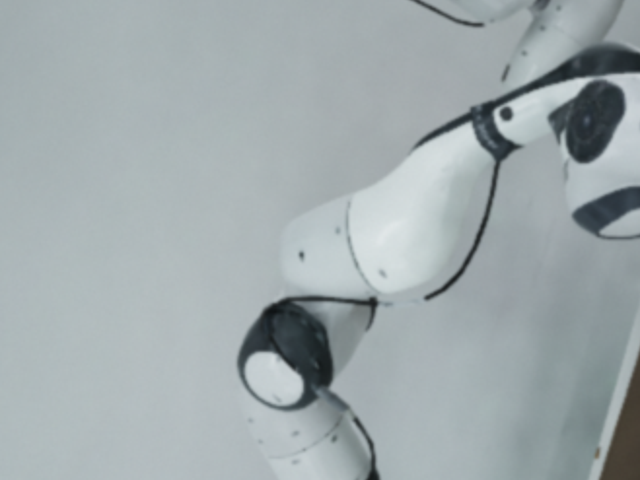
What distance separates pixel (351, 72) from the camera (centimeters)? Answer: 192
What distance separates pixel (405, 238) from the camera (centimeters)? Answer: 94
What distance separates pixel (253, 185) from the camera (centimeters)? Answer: 179
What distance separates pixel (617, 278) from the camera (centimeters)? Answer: 208
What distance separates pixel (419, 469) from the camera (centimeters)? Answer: 179
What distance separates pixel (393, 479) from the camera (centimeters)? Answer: 177
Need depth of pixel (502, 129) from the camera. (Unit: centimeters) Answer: 94
